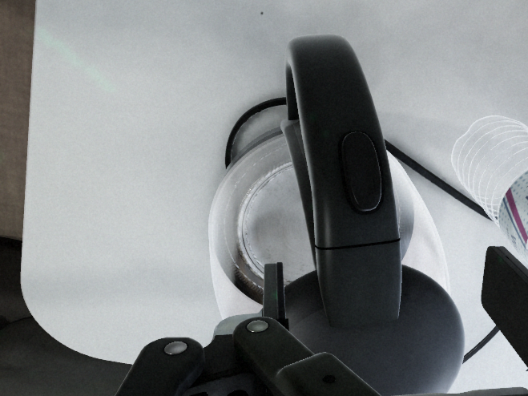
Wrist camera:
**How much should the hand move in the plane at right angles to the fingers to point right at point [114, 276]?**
Left by 17.1 centimeters, down by 11.3 centimeters

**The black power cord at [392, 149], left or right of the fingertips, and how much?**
Right by 5.6 centimeters

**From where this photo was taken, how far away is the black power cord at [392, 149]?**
38.9 centimeters

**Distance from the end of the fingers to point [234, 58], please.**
23.9 centimeters

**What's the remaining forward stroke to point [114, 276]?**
24.6 centimeters

